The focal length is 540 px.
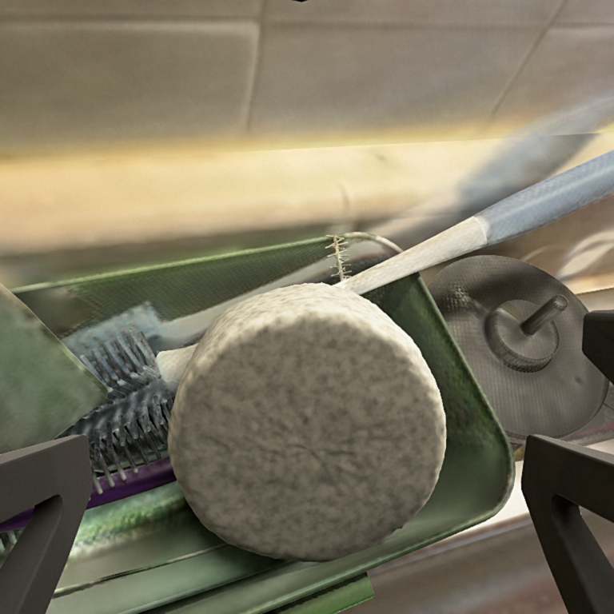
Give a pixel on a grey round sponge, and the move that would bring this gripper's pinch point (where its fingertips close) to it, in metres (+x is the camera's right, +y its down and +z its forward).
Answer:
(266, 394), offset (-0.012, -0.010, 0.032)

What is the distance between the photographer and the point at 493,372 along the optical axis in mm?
228

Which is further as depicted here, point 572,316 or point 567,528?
point 572,316

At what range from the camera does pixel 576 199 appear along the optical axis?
186 millimetres

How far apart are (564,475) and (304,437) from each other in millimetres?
76

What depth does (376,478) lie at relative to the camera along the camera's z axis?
6.44 inches

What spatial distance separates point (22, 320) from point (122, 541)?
0.087 m

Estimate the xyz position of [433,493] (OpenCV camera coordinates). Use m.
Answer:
(0.049, 0.072, 0.207)

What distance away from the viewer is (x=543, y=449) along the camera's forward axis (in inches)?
4.44

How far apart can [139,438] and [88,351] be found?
0.040 m

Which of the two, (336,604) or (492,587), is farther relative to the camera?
(492,587)

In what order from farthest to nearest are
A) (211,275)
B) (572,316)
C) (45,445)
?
(572,316) → (211,275) → (45,445)

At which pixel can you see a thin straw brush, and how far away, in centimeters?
[336,241], 19.3 centimeters

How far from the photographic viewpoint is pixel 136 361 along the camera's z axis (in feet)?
0.636

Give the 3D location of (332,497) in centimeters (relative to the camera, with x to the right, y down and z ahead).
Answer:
(0.8, 5.9, 16.5)

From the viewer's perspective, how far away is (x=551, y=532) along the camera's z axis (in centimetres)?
10.9

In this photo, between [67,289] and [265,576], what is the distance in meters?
0.124

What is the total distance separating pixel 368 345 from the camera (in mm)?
153

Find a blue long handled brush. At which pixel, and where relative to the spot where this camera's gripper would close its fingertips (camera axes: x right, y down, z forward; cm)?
(542, 205), offset (8.1, -7.0, 6.2)

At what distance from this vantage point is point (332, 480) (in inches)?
6.46
